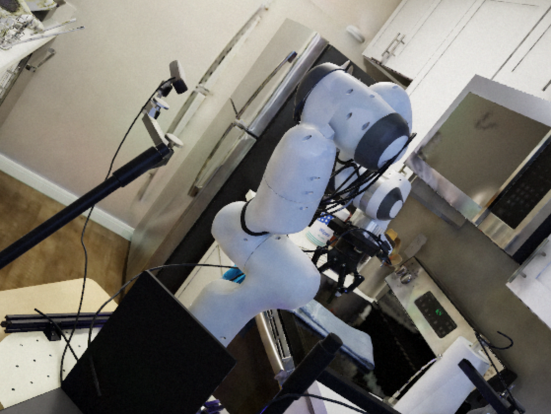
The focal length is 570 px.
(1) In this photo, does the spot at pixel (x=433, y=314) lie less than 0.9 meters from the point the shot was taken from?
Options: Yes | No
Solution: No
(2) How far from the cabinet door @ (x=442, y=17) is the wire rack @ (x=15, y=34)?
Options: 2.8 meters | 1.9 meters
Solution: 1.9 meters
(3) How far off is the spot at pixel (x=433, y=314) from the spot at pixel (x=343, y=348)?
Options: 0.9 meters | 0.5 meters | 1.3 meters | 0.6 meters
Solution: 0.5 meters
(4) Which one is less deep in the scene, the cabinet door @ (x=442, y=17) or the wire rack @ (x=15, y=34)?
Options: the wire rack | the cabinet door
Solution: the wire rack
